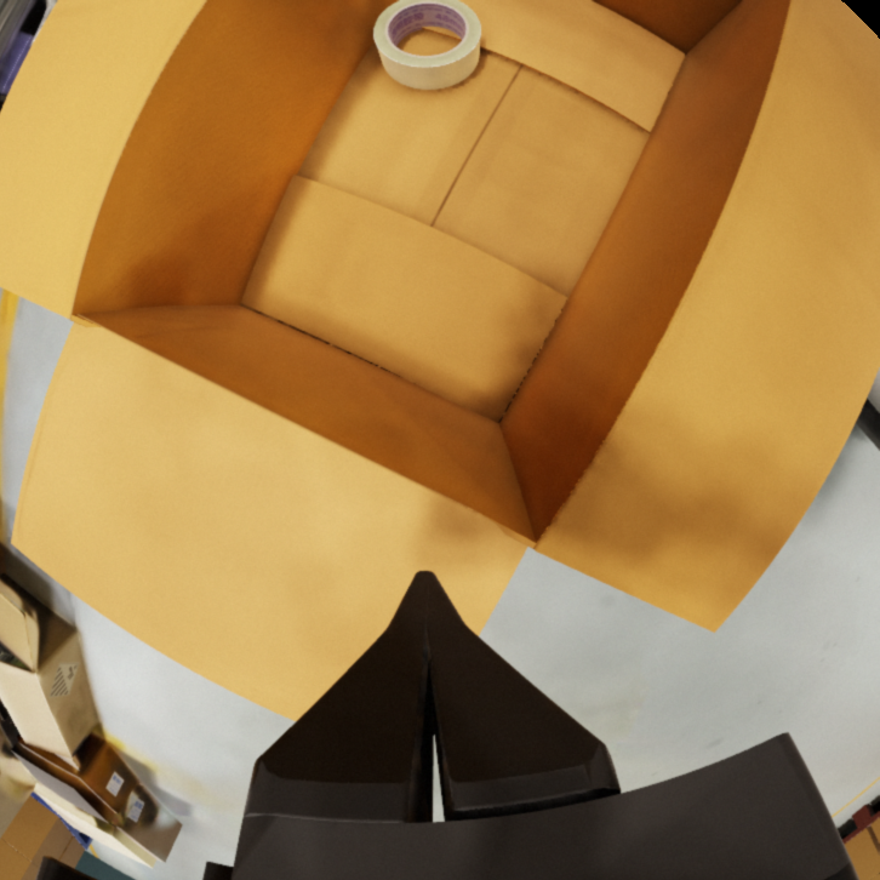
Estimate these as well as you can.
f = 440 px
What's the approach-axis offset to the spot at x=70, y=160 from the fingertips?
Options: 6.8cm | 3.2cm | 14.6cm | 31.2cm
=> 14.6cm
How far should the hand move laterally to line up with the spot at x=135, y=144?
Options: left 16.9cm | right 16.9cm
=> left 16.9cm
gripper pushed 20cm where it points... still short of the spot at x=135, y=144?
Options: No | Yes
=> No
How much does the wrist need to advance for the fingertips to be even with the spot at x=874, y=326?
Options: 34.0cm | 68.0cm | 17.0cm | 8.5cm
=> 8.5cm
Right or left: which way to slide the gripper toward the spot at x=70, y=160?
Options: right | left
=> left
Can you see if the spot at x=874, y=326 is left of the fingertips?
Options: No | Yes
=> No
